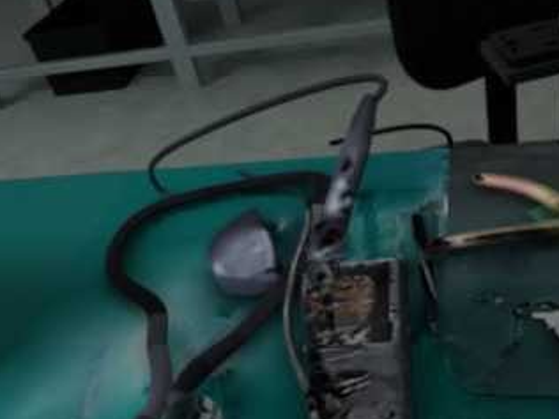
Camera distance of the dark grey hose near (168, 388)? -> 39.9 cm.
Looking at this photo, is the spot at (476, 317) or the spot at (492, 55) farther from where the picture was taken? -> The spot at (492, 55).
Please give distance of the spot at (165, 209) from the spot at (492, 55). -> 35.4 cm.
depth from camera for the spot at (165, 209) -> 58.3 cm.
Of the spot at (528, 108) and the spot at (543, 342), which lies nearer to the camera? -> The spot at (543, 342).
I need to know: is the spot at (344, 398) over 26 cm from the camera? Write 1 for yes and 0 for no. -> 1
